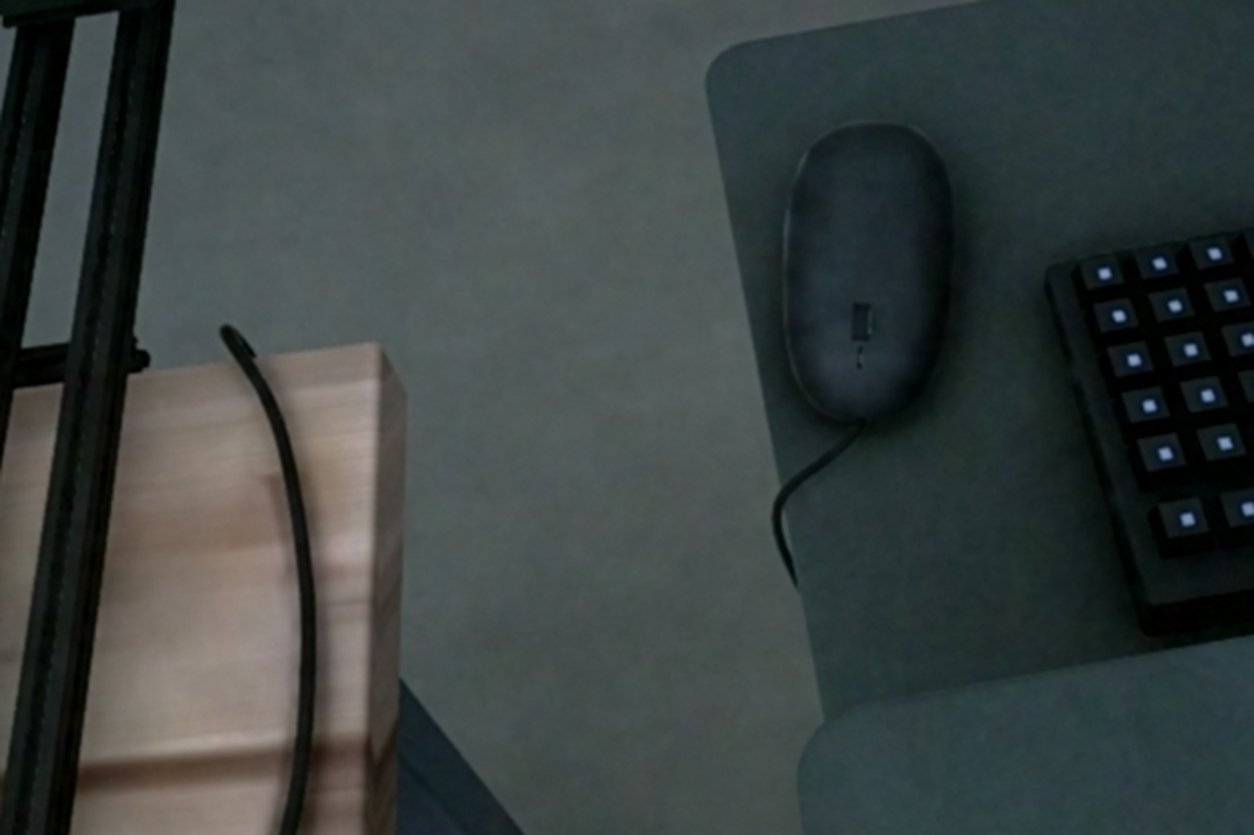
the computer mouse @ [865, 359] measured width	0.06m
